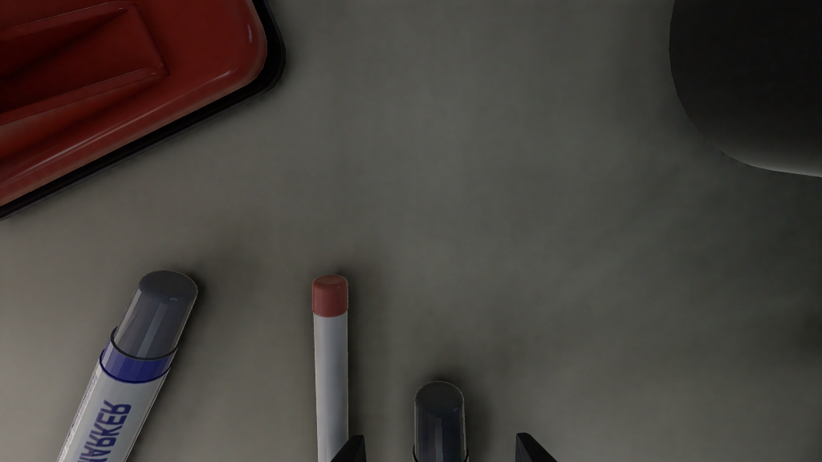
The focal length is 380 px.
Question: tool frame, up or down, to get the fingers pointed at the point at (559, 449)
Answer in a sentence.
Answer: To aim directly at the point at (559, 449), the end effector must shift, in its own frame, down.

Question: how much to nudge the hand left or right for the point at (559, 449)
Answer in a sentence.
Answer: The horizontal offset in the image from the tool tip to the point at (559, 449) is 3.6 cm right.

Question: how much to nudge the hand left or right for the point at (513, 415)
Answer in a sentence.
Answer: The horizontal offset in the image from the tool tip to the point at (513, 415) is 2.2 cm right.

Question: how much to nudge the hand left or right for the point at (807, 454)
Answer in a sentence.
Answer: The horizontal offset in the image from the tool tip to the point at (807, 454) is 10.8 cm right.

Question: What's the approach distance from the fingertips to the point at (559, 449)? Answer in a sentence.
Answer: Moving straight along its axis, the tool tip reaches the level of the point at (559, 449) after 1.3 cm.

